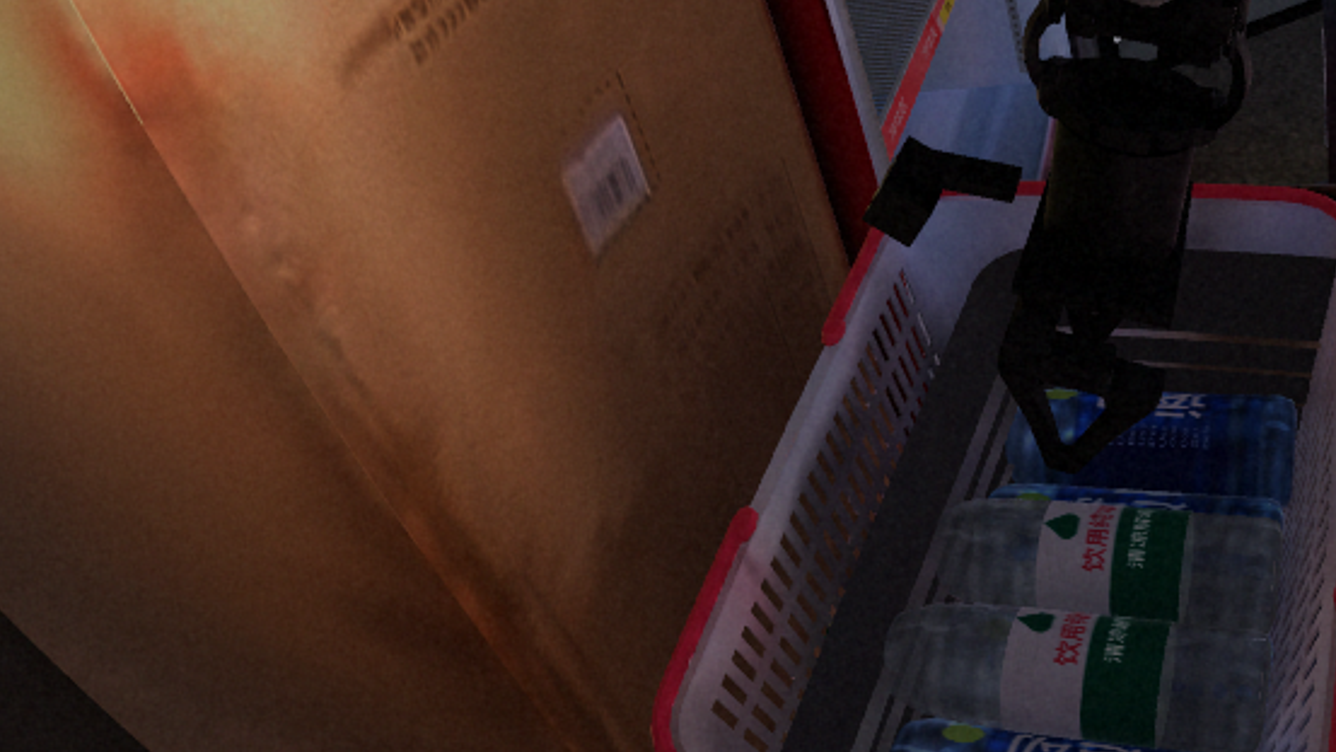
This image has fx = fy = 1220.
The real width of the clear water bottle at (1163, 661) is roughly 6.1 cm.
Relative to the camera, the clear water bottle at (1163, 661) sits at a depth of 52.7 cm.
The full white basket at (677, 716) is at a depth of 53.1 cm.
